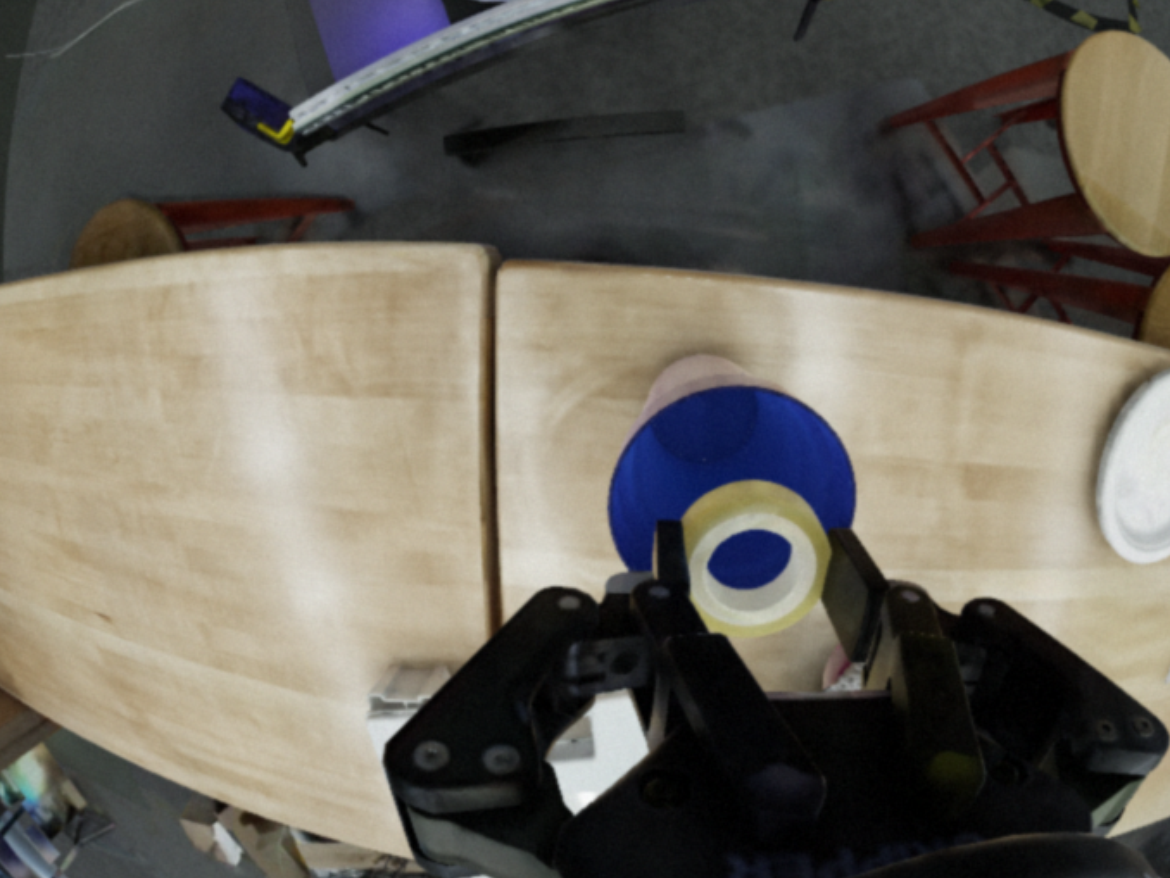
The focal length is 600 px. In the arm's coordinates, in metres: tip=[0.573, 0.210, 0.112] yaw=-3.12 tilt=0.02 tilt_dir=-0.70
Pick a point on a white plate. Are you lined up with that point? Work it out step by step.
White plate: at (1143, 490)
Spot straight below the gripper: (704, 405)
Error right in the image: about 0.349 m
Error up in the image: about -0.034 m
Image right, in the arm's axes = (cos(yaw), sin(yaw)) = (cos(-3.12), sin(-3.12)) = (-1.000, -0.022)
Image up, in the arm's axes = (-sin(yaw), cos(yaw)) = (0.022, -1.000)
Move = error right * image right + error up * image up = 0.349 * (-1.000, -0.022) + (-0.034) * (0.022, -1.000) = (-0.350, 0.026) m
Target = tip + move = (0.573, 0.210) + (-0.350, 0.026) = (0.223, 0.236) m
Distance to move = sqrt((-0.350)^2 + 0.026^2) = 0.351 m
Lined up (within 0.02 m)? 0.351 >= 0.02, so no
